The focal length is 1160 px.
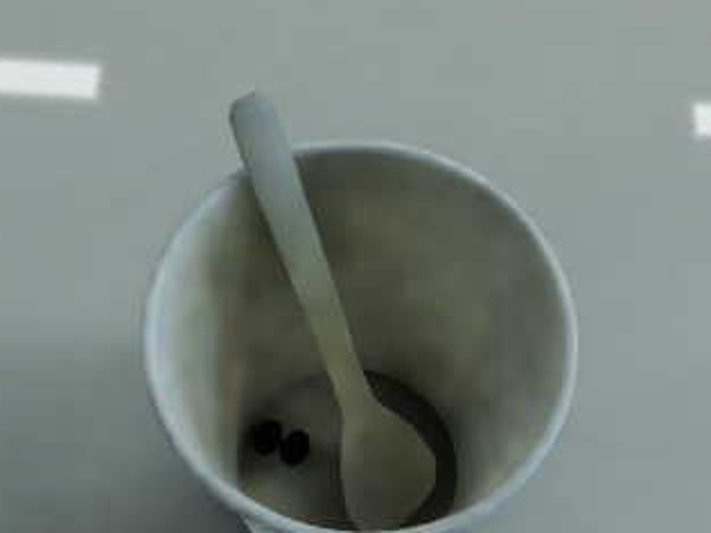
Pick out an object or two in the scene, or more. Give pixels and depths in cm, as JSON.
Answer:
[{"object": "spoon", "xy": [387, 450], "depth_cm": 30.8}]

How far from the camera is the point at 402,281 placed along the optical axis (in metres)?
0.298

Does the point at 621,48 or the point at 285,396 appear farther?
the point at 621,48

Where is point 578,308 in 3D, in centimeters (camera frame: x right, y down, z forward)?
(7.1, 1.3, 36.4)

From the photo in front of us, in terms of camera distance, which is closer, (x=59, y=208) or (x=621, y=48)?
(x=59, y=208)

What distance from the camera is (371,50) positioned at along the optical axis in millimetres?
402

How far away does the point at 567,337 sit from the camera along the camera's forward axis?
9.31 inches

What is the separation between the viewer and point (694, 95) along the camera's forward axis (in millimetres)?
400

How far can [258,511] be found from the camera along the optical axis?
22.0 centimetres

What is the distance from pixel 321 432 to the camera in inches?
13.24

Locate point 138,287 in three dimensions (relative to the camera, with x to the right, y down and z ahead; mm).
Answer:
(-65, 6, 362)

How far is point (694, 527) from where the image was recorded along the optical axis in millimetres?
335

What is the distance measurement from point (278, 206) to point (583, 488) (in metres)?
0.143

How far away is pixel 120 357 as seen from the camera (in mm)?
353

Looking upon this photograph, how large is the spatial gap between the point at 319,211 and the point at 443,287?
0.040 metres

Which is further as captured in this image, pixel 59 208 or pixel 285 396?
pixel 59 208

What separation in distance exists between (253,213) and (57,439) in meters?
0.117

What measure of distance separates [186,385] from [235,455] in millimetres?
69
